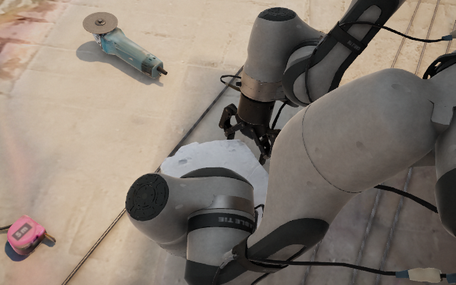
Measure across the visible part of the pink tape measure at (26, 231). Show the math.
Real span: about 7.3 cm
Edges: (19, 218), (35, 248)
Span in the image = sqrt((35 - 19)^2 + (248 - 218)^2) = 34 px
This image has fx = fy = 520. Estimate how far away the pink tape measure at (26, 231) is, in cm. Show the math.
Distance = focal length * real span / span in the image = 520 * 7.3 / 34 = 111.6 cm
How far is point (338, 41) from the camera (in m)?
0.890
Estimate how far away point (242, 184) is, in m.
0.743
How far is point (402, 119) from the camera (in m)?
0.464
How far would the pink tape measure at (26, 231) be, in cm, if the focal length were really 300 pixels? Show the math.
Distance = focal length * real span / span in the image = 300 * 7.3 / 34 = 64.4 cm
